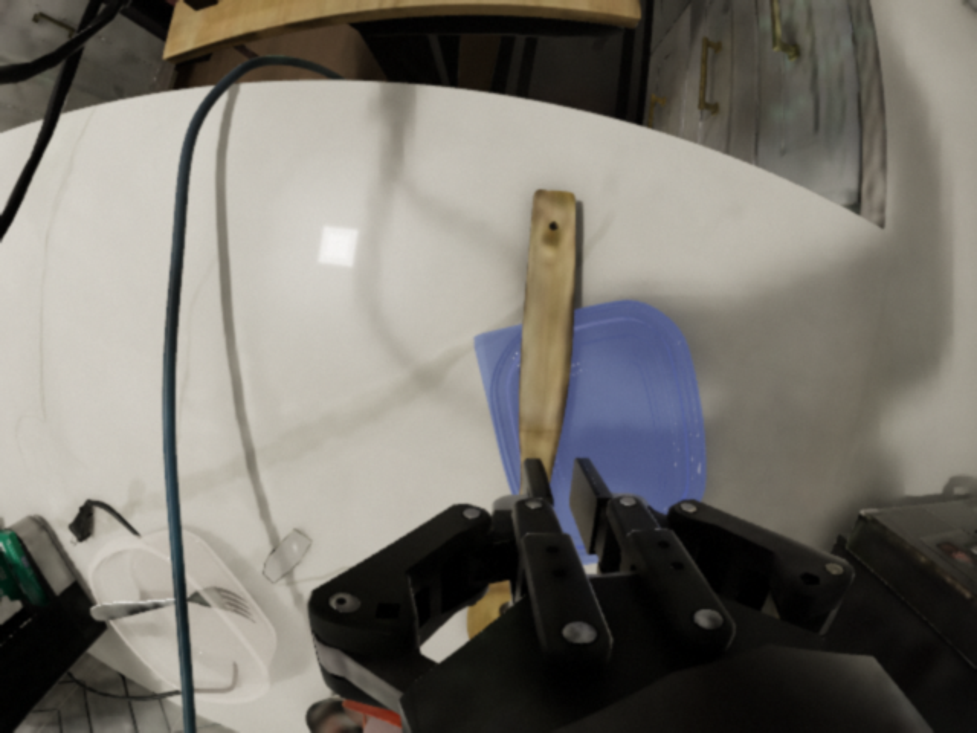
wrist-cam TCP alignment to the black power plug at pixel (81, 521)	0.399 m to the left, 0.113 m down.
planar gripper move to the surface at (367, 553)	0.106 m to the left, 0.097 m down.
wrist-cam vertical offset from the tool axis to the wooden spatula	0.036 m up.
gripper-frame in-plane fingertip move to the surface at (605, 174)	0.040 m to the right, 0.140 m up.
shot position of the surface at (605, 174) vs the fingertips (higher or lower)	Higher.
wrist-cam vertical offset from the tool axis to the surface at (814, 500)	0.074 m down.
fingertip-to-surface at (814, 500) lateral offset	0.226 m to the right.
